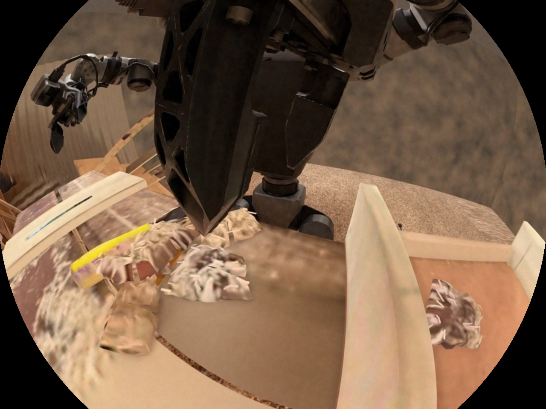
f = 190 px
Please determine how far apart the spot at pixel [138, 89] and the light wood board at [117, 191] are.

Approximately 24 cm.

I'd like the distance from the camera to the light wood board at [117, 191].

Roughly 29 cm from the viewpoint.

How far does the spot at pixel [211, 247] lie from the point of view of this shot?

It's 20 cm away.

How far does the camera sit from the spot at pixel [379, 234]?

Around 11 cm.

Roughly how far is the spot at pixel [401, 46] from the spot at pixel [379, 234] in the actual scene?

They're about 25 cm apart.

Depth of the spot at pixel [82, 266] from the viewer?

About 12 cm.

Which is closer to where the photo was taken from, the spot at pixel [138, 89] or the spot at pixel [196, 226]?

The closer one is the spot at pixel [196, 226].

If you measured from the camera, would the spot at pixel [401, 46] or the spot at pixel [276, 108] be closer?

The spot at pixel [401, 46], it seems.

